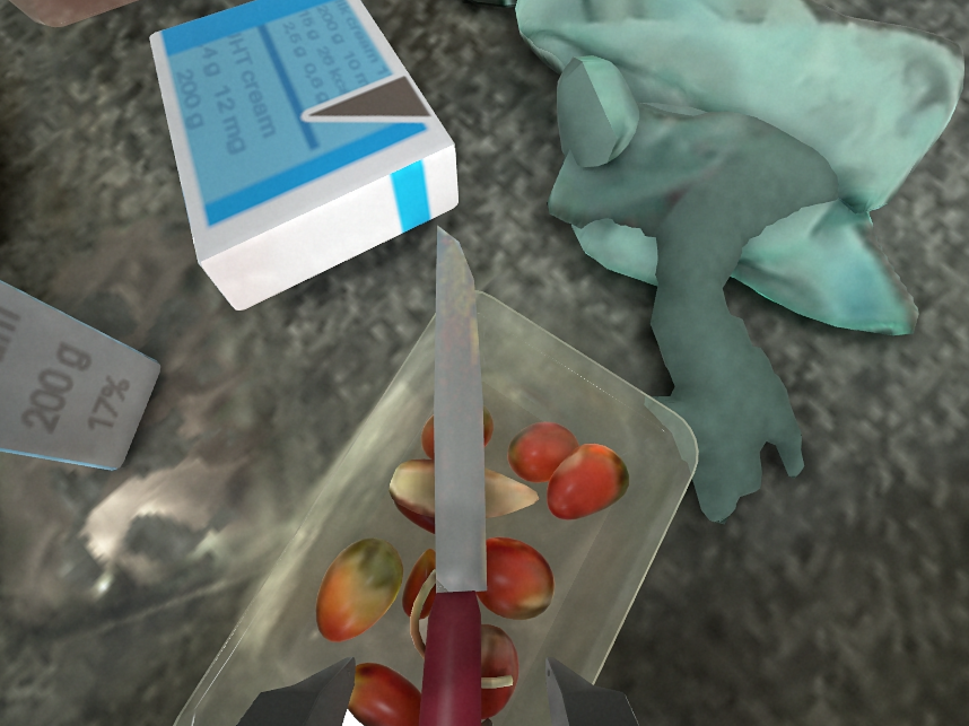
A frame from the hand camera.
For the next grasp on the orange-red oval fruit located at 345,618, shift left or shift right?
Left
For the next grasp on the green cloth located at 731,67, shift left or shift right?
Right
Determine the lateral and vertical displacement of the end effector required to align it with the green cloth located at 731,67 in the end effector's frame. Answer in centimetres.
Right 9.2 centimetres and up 18.4 centimetres
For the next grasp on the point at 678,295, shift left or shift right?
Right
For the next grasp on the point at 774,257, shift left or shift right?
Right
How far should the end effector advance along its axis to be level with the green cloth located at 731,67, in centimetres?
3.2 centimetres
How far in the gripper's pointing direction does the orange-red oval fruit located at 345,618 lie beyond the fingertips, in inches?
0.7 inches
